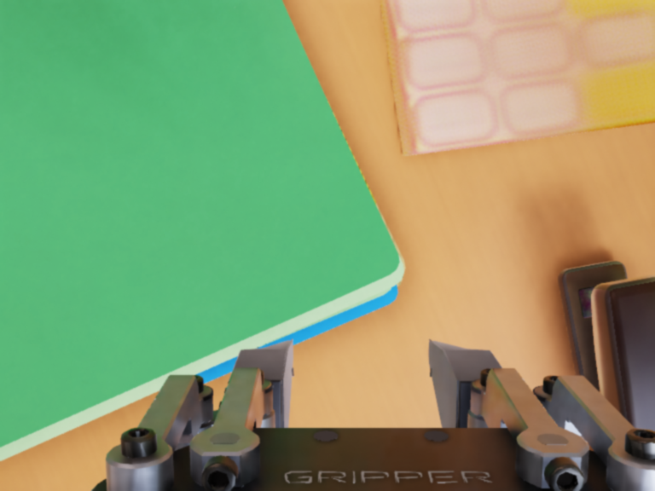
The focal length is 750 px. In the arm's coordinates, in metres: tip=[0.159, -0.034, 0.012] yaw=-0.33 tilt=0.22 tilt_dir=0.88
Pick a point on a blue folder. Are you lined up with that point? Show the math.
Blue folder: pixel (320, 329)
Spot straight below the gripper: (333, 324)
Offset right in the picture ≈ -0.006 m
Offset up in the picture ≈ -0.002 m
Picture right, in the arm's axes = (cos(yaw), sin(yaw)) = (cos(-0.33), sin(-0.33)) = (0.946, -0.324)
Picture up, in the arm's axes = (-sin(yaw), cos(yaw)) = (0.324, 0.946)
Move = offset right × picture right + offset up × picture up = -0.006 × (0.946, -0.324) + (-0.002) × (0.324, 0.946) = (-0.006, 0.000) m
Goal = tip + move = (0.159, -0.034) + (-0.006, 0.000) = (0.153, -0.034) m
Length of the move = √((-0.006)² + 0.000²) = 0.006 m
Lined up (within 0.02 m)? 0.006 < 0.02, so yes
